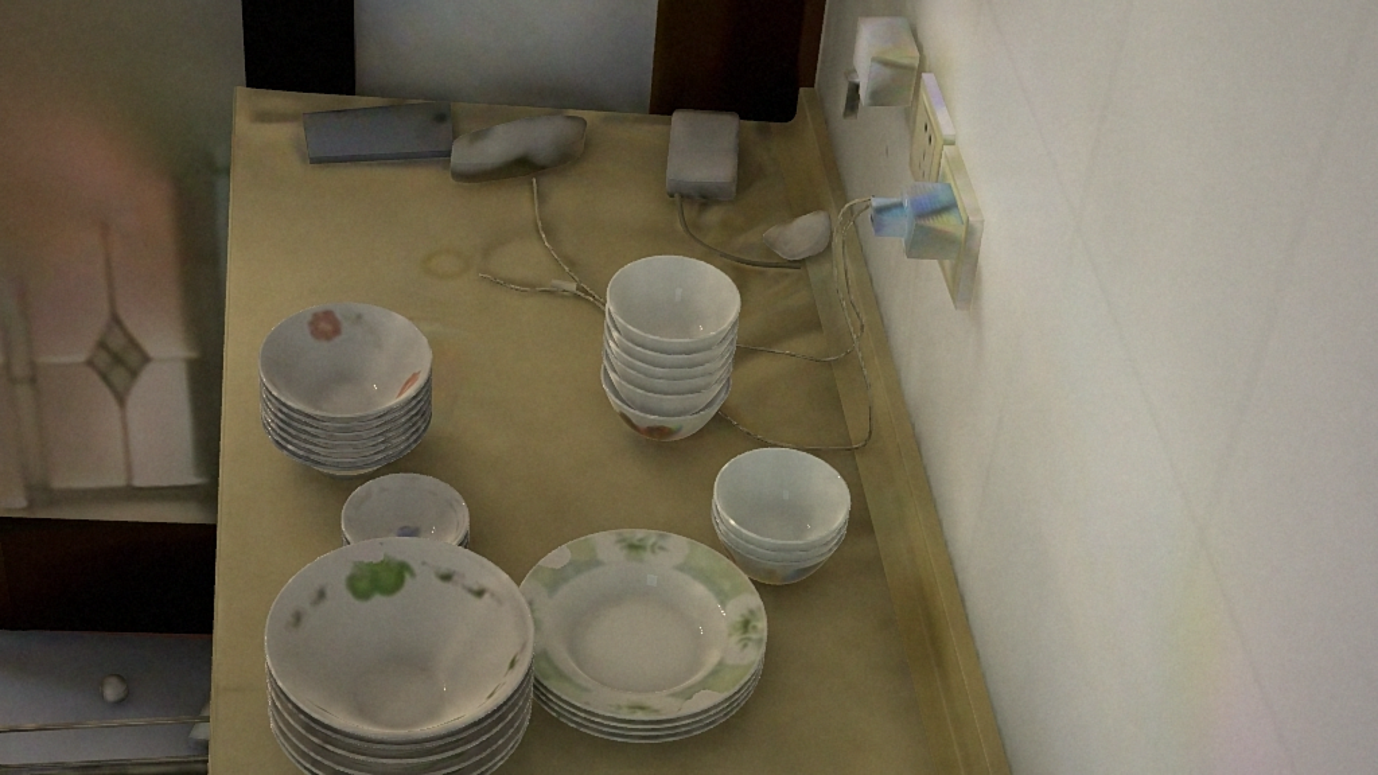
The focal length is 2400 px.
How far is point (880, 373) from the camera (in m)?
2.169
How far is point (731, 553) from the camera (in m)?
1.989
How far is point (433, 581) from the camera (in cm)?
185.6
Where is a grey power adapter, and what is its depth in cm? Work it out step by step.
Pixel: (716, 148)
Edges: (669, 153), (737, 156)
Apparent size = √((737 − 669)² + (156 − 153)²) = 68 px
Physical size ≈ 6.9 cm
Distance = focal length × physical size ÷ apparent size = 2400 × 6.9 ÷ 68 = 243.5 cm
